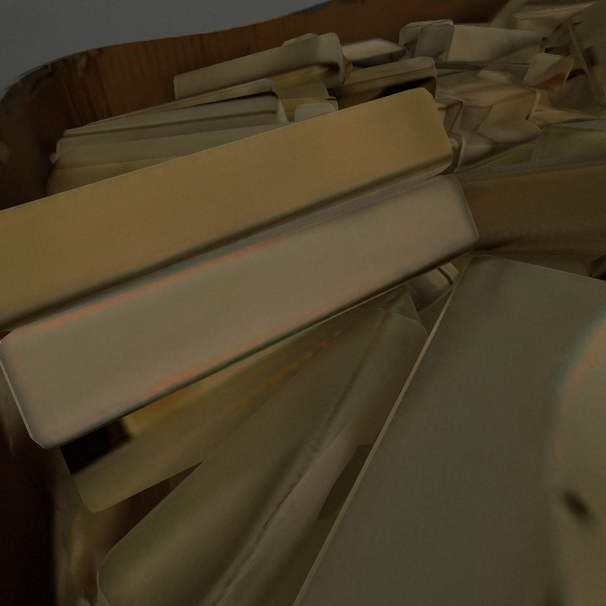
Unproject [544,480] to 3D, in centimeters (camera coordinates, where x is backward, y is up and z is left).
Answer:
(-5.5, -2.2, -3.0)

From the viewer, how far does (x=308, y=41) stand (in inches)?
8.09

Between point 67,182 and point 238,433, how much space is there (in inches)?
5.09

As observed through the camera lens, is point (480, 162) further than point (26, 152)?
Yes

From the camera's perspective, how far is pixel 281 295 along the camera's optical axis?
8.1 cm

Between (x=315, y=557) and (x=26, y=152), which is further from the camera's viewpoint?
(x=26, y=152)

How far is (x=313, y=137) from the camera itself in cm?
8.3

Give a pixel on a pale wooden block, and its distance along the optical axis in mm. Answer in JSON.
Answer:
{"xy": [235, 314], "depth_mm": 77}

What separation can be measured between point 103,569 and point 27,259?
5.1 cm

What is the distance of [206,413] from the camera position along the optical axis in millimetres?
91

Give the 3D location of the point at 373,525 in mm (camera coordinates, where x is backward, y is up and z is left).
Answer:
(-51, -27, -8)

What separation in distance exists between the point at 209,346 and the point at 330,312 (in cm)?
2.7

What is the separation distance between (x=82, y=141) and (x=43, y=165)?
0.020 m

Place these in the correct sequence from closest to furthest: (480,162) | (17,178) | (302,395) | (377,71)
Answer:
(302,395) < (17,178) < (480,162) < (377,71)

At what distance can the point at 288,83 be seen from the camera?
0.709 feet

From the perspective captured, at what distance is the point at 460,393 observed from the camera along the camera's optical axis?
0.065m

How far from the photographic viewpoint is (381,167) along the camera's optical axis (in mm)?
89

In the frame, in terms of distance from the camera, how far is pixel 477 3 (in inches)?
13.19
